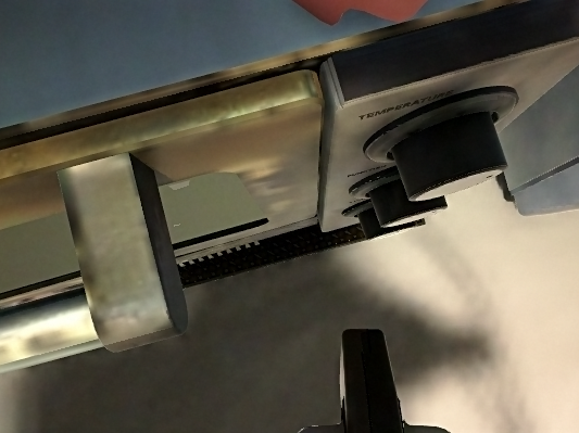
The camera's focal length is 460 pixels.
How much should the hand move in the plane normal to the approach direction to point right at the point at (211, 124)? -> Left: 4 cm; up: 6 cm.
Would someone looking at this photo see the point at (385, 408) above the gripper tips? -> No.
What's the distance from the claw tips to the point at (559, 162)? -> 19 cm.
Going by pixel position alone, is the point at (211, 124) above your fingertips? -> Yes.
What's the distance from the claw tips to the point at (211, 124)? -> 7 cm.
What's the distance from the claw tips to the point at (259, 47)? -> 8 cm.
